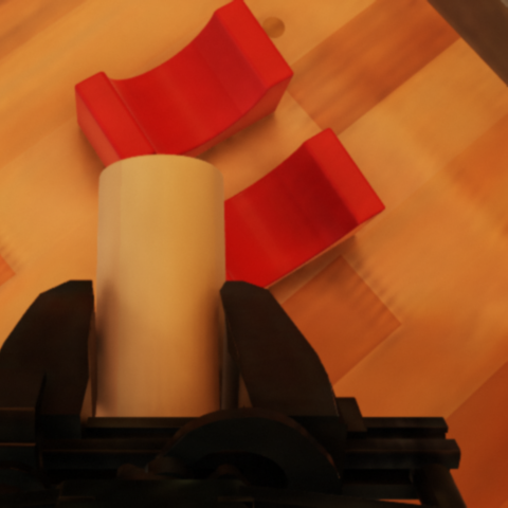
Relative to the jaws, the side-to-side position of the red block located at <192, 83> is 0.9 centimeters to the right.
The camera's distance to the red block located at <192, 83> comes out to 25.3 centimeters.
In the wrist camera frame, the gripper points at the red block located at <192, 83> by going up.
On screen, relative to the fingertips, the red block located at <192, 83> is higher.
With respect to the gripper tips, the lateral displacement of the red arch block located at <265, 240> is 3.1 centimeters to the right.
